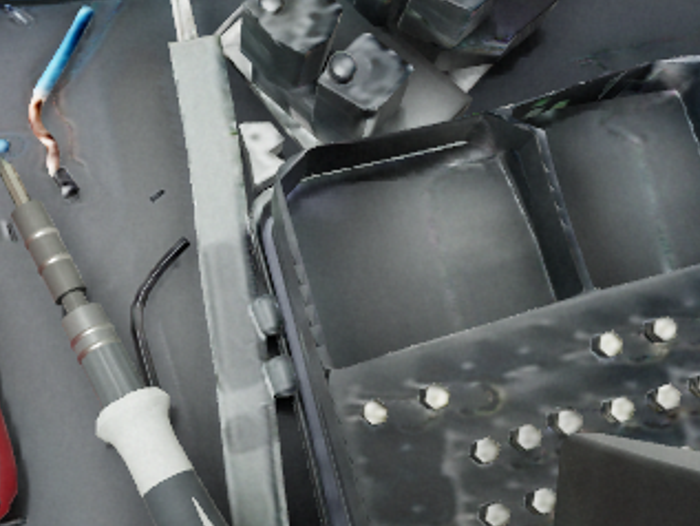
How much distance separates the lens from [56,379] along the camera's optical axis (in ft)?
0.777

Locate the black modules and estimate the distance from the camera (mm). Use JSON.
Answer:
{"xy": [345, 27], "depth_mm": 241}

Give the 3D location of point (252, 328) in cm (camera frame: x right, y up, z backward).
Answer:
(-2.0, -1.3, -23.1)

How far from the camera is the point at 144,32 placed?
0.254m

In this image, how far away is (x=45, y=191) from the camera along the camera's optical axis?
0.802ft

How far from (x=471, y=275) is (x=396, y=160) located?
0.027m

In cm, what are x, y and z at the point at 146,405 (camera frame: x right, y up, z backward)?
(-3.9, -2.7, -21.9)

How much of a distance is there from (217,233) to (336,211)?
0.082ft

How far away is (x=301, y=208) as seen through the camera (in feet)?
0.750

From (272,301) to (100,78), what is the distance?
6.6 centimetres

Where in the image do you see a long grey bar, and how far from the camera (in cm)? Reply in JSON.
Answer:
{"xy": [250, 513], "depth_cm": 22.4}

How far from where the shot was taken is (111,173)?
247 mm

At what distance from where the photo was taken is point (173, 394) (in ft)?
0.785

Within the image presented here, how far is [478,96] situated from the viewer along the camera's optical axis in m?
0.261

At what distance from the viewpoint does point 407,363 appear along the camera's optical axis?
20.2 centimetres

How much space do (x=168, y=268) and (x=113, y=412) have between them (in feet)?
0.127
